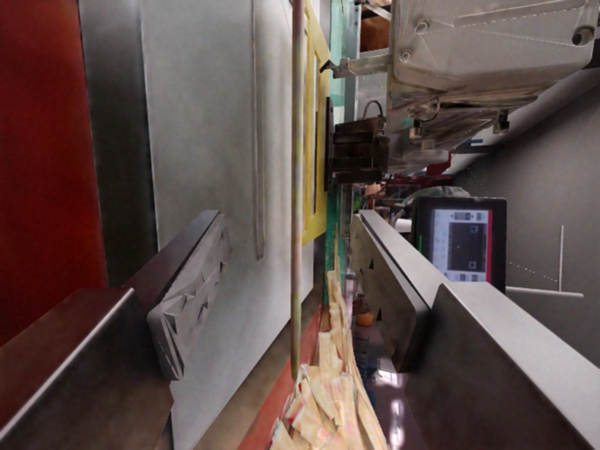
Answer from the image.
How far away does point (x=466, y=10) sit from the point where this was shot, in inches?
Its depth is about 8.0 inches.
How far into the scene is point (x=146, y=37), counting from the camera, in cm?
11.0 centimeters.
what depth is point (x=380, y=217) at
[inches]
Close to 2.6 inches.
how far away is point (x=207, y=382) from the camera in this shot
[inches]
Looks like 6.4 inches.
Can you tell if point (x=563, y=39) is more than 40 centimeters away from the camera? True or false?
False
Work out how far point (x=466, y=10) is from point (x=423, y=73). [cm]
roughly 5.4 centimeters
